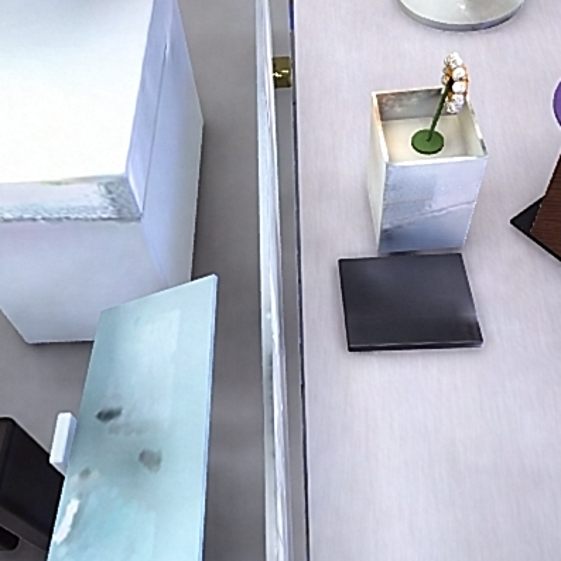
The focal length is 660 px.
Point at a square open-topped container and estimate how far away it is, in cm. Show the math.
Position in the image: (403, 190)
Edges: (421, 87), (434, 248)
Apparent size = √((434 − 421)² + (248 − 87)²) = 162 px
True size ≈ 14.7 cm
Distance = focal length × true size ÷ apparent size = 660 × 14.7 ÷ 162 = 59.9 cm
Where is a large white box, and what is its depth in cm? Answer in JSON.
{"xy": [60, 38], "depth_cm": 51.2}
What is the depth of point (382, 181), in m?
0.552
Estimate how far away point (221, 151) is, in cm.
73.0
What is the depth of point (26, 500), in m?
0.418
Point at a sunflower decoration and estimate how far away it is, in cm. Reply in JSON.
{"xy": [455, 88], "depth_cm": 50.6}
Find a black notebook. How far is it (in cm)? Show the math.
Position in the image: (409, 317)
Edges: (343, 306), (473, 299)
Apparent size = √((473 − 343)² + (306 − 299)²) = 130 px
True size ≈ 11.2 cm
Distance = focal length × true size ÷ apparent size = 660 × 11.2 ÷ 130 = 56.9 cm
